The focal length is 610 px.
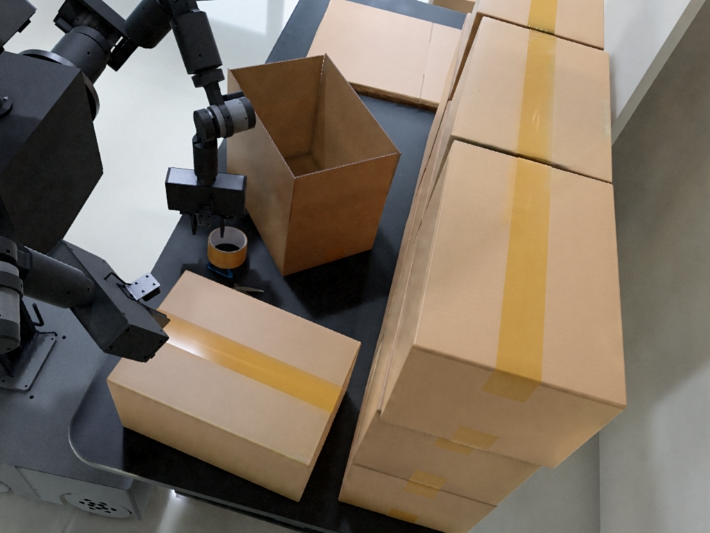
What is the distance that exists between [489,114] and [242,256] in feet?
2.243

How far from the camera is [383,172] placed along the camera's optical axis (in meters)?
1.295

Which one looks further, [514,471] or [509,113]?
[509,113]

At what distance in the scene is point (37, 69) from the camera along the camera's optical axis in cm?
103.9

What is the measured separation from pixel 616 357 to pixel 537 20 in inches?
28.10

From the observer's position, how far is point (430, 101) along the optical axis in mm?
1858

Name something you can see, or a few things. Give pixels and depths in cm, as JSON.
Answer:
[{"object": "open brown cardboard box", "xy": [301, 178], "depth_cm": 118.6}, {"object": "taped brown box", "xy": [278, 375], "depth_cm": 105.2}, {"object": "stacked brown box", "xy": [548, 89], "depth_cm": 100.4}]

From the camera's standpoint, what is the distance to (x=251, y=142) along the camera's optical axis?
1342mm

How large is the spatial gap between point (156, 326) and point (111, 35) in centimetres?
77.9

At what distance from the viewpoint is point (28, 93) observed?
3.282 ft

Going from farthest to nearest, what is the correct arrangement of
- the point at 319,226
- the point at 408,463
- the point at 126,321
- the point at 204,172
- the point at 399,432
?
the point at 319,226
the point at 204,172
the point at 408,463
the point at 399,432
the point at 126,321

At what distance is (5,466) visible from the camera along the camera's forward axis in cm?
151.8

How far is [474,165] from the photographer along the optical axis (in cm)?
86.0

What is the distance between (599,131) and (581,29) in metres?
0.302

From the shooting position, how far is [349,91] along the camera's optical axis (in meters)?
1.388

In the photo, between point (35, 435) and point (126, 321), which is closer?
point (126, 321)

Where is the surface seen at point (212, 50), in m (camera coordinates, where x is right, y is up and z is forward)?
(-0.252, 0.382, 1.086)

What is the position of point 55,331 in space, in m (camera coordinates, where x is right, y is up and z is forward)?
(-0.848, -0.183, 1.736)
